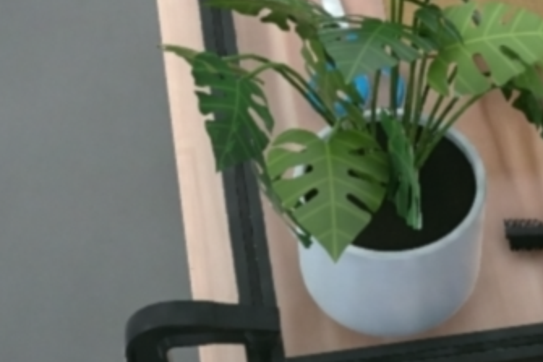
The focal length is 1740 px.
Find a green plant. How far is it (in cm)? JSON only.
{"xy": [373, 234], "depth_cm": 85.0}
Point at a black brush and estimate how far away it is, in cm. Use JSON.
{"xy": [522, 231], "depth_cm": 94.0}
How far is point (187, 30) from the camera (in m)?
1.066
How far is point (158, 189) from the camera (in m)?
2.056
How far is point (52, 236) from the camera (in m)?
2.022
